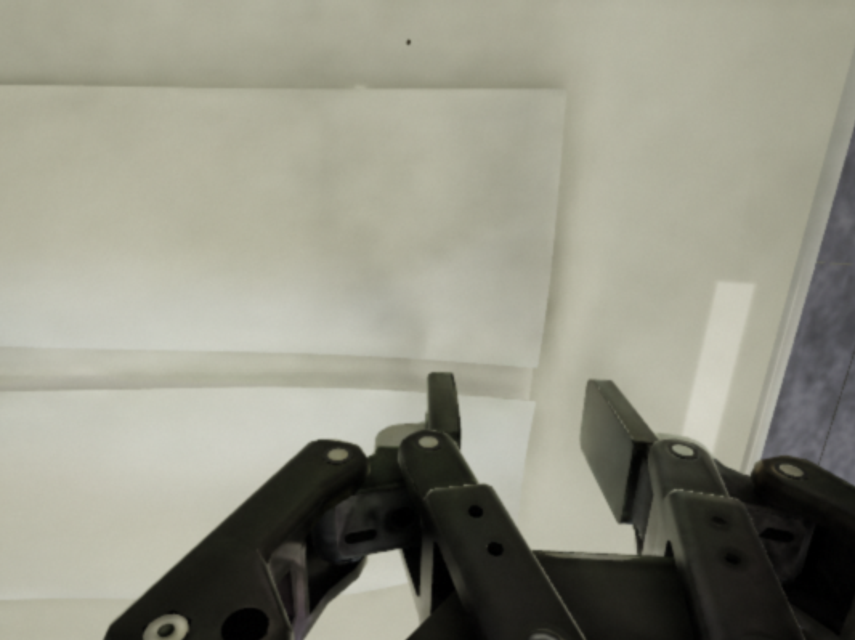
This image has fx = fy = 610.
Q1. Fingers closer to the spot at pixel column 21, row 528 or the spot at pixel column 380, row 101?
A1. spot at pixel column 380, row 101

Q2. Sideways distance, fingertips to the spot at pixel column 257, row 411 in centimeters?
A2. 7.8 left

Q3. How much do I need to move up or down, in my own frame, to center the gripper on the spot at pixel column 257, row 411 in centimeters?
A3. 1.0 down

